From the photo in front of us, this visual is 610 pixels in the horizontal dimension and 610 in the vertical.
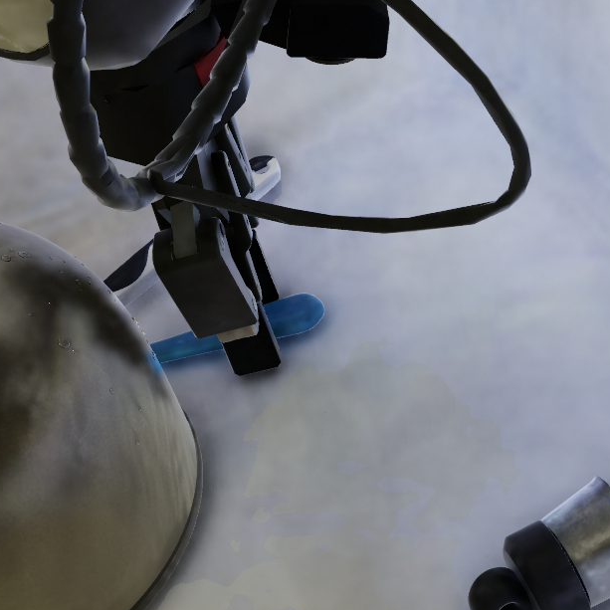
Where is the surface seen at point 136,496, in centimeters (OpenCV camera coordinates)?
(-6.4, 7.3, 76.4)

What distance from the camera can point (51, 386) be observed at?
735 mm

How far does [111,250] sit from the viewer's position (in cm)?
96.5

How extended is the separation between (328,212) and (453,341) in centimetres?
12.4

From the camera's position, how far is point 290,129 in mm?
974

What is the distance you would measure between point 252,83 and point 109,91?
0.198m

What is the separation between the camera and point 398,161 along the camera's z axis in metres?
0.957

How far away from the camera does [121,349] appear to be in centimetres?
77.1

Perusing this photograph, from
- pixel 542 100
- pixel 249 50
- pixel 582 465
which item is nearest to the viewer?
pixel 249 50

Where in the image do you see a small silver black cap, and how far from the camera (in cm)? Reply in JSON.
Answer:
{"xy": [595, 541], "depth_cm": 69.3}

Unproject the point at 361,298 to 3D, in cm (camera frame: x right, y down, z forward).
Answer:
(2.5, -0.3, 88.7)

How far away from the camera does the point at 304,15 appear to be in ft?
2.375

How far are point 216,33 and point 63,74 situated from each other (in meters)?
0.219

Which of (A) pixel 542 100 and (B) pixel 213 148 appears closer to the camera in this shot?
(B) pixel 213 148

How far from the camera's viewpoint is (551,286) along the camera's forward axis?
85.4 centimetres

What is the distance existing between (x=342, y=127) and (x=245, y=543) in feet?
0.853

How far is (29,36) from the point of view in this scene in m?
0.605
